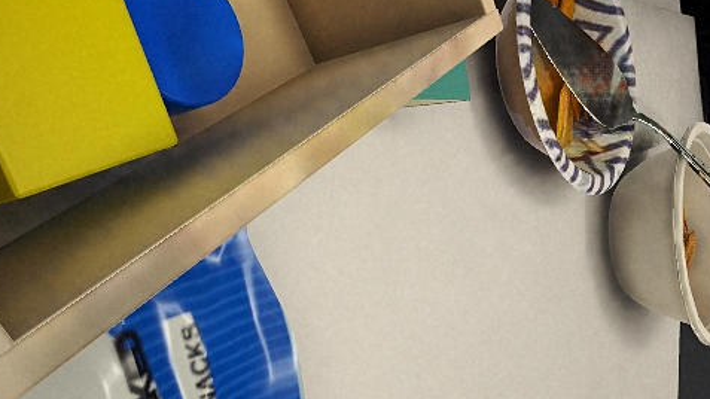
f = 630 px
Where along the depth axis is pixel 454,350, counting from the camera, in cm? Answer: Estimated at 29.8 cm.
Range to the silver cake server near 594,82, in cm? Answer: Approximately 36.9 cm.
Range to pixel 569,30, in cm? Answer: I'd estimate 36.5 cm.
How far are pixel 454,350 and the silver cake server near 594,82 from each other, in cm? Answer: Roughly 18.3 cm.
